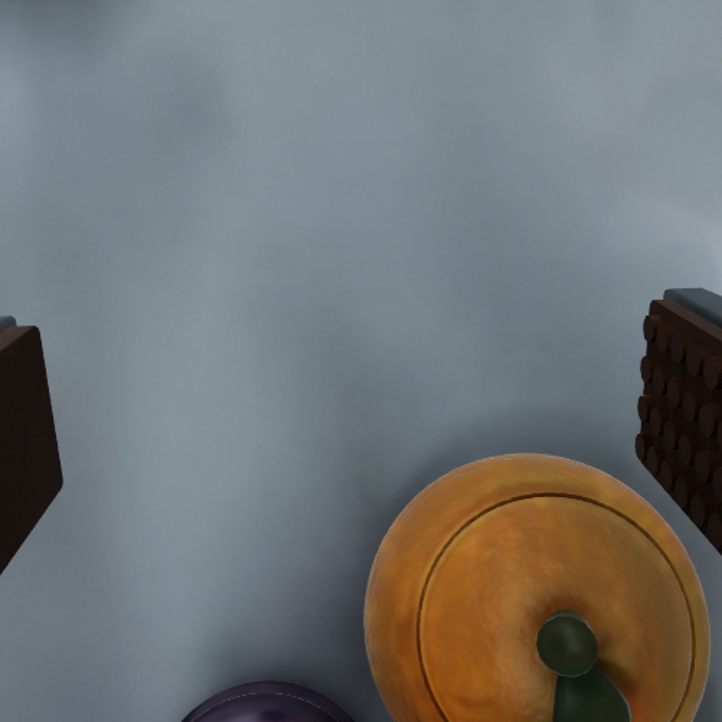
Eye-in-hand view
[INFO] more remote of the spot at <686, 113> and the orange jar at <453, 512>: spot at <686, 113>
[INFO] more remote of the spot at <644, 447> and the spot at <567, 594>: spot at <567, 594>
[INFO] more remote of the spot at <644, 326> and the spot at <358, 301>: spot at <358, 301>
[INFO] camera range to the spot at <218, 209> (inches): 12.0
[INFO] the spot at <531, 72> camera range (inches): 12.5
[INFO] distance from the orange jar at <453, 512> to the spot at <218, 209> (inches): 5.8
